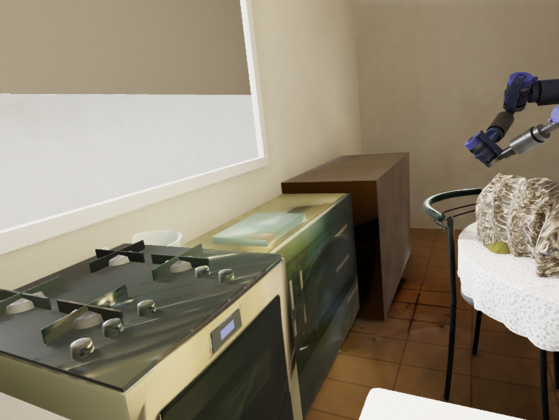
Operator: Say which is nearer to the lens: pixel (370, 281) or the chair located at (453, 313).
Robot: The chair located at (453, 313).
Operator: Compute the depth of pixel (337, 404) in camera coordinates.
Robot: Approx. 1.66 metres.
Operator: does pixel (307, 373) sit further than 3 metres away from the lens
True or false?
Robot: False.
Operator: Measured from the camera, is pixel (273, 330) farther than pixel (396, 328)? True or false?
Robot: False.
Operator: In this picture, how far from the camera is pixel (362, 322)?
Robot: Approx. 2.28 metres.
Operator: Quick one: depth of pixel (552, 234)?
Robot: Approx. 1.07 metres.
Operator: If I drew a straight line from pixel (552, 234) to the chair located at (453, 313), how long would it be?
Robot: Approx. 0.55 metres.
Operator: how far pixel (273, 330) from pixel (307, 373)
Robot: Approx. 0.64 metres.
